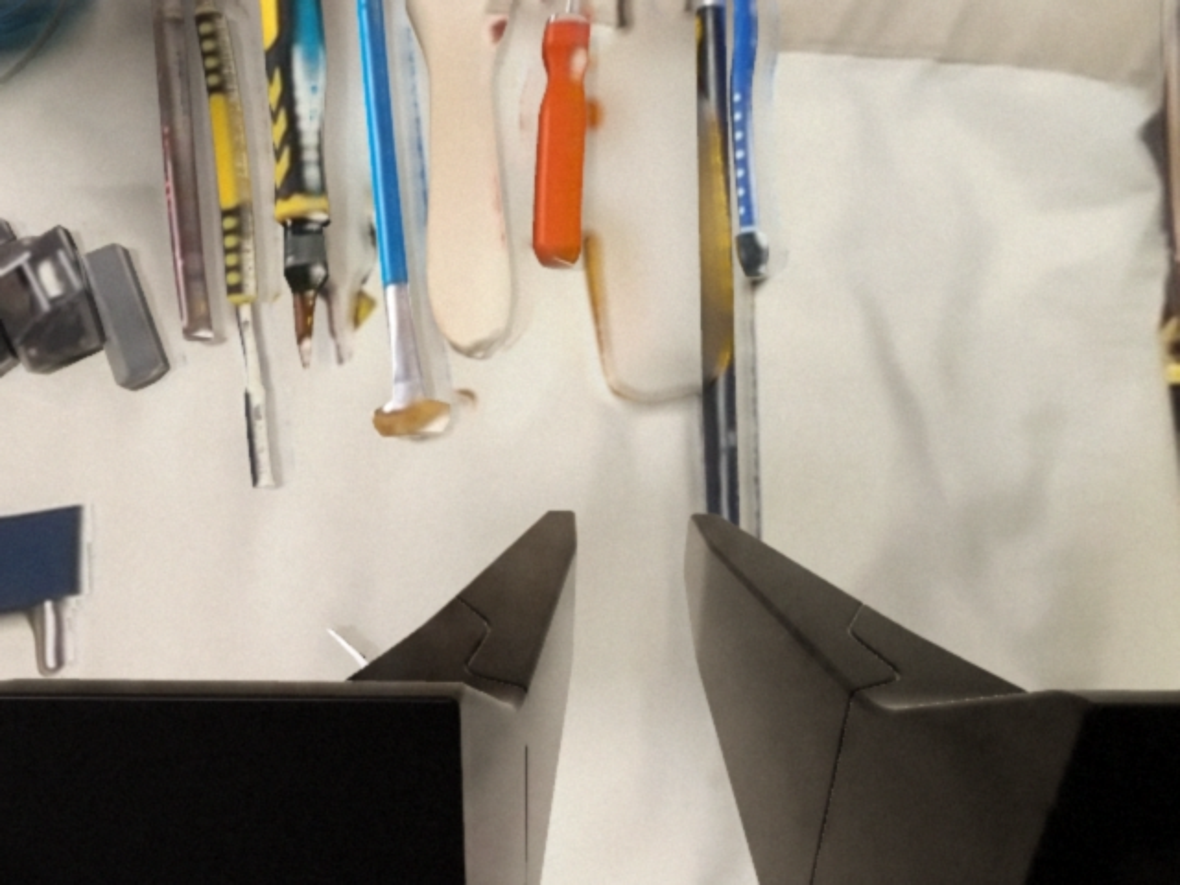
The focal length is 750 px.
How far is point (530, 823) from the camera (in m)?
0.068
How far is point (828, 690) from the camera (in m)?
0.065
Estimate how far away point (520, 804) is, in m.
0.061
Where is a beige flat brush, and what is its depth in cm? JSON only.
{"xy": [452, 262], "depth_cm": 19.1}
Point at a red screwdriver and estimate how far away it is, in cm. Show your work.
Location: (570, 131)
Endpoints: (554, 269), (567, 5)
Size in pixels = √((567 - 554)² + (269 - 5)²) = 264 px
Physical size ≈ 6.9 cm
Distance = focal length × physical size / size in pixels = 750 × 6.9 / 264 = 19.6 cm
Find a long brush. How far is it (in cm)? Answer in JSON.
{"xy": [721, 345], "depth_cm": 19.2}
